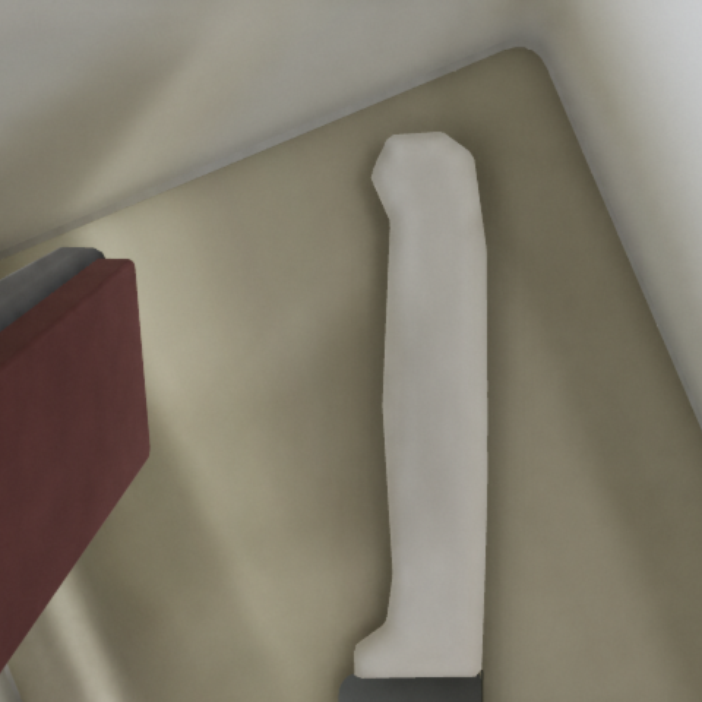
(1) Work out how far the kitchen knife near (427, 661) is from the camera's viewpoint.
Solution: 247 mm
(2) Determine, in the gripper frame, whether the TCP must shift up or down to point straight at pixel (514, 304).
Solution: Down
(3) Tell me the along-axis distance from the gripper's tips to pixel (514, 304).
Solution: 150 mm
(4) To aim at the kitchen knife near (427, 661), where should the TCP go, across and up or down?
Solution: Left: 11 mm and down: 110 mm
